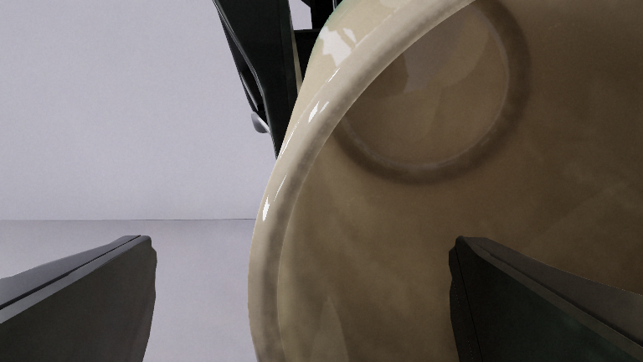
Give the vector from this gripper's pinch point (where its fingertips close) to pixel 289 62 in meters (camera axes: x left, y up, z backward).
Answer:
(0.006, 0.059, -0.049)

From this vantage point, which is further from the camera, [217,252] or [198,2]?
[217,252]

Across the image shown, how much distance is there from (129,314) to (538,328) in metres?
0.065

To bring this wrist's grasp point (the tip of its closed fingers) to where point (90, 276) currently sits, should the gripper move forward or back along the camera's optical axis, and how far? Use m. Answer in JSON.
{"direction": "back", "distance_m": 0.030}

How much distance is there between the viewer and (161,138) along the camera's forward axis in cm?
84.9

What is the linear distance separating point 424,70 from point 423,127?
0.78 inches

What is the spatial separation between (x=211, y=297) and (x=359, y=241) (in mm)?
653

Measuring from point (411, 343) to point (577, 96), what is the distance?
3.40 inches

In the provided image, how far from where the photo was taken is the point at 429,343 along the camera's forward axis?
0.124 meters

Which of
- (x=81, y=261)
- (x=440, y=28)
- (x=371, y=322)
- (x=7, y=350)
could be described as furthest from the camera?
(x=440, y=28)

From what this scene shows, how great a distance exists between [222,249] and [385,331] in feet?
2.494

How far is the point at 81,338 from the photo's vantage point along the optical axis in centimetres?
7.8

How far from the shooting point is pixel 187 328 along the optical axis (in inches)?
28.16

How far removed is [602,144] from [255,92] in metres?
0.128

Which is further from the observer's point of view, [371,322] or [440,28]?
[440,28]

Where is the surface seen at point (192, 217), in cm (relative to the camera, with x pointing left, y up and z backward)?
(21.2, -6.0, -92.5)

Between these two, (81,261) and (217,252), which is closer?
(81,261)

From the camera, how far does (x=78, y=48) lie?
2.542 ft

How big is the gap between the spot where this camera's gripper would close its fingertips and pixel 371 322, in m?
0.017

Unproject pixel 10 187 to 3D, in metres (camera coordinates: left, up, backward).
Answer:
(0.490, -0.010, -0.887)

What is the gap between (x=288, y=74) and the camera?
0.158 meters

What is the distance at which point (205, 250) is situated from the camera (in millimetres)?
856

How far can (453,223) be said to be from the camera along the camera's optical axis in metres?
0.174

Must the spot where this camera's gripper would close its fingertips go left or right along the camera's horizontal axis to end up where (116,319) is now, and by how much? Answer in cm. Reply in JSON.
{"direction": "left", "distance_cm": 3.0}

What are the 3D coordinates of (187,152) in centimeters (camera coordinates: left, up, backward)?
(20.4, 4.4, -86.2)

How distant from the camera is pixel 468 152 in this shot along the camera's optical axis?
200 mm

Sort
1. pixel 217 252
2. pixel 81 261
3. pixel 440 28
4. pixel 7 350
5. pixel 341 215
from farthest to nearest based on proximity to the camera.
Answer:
pixel 217 252, pixel 440 28, pixel 341 215, pixel 81 261, pixel 7 350
